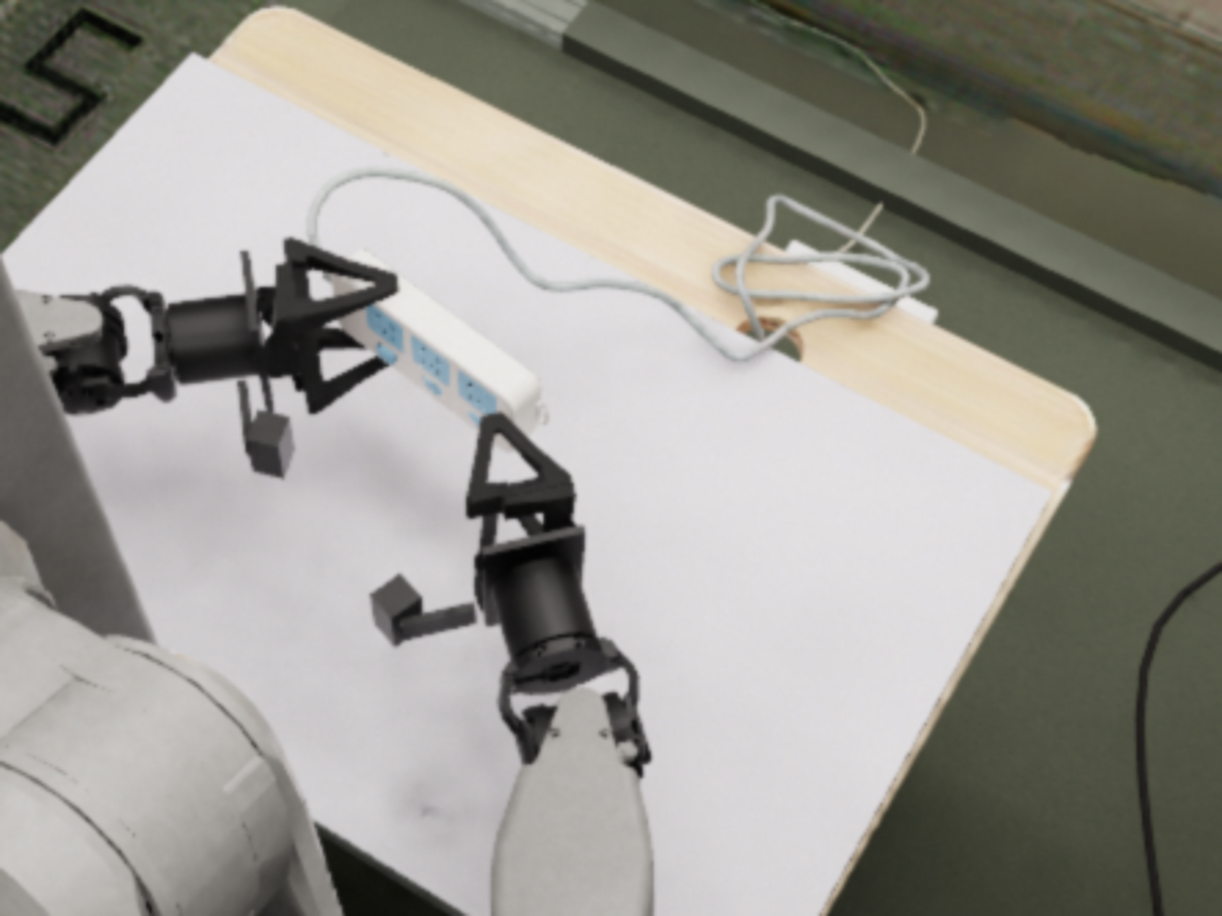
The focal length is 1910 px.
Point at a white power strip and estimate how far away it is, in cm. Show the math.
Pixel: (459, 357)
Opposite edges: (372, 303), (537, 425)
Size in pixels = √((537 − 372)² + (425 − 303)²) = 205 px
Real size ≈ 13.8 cm
Depth = focal length × real size / size in pixels = 1910 × 13.8 / 205 = 128.6 cm
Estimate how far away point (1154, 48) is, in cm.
253.2
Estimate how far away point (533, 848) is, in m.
1.07
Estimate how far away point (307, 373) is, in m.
1.34
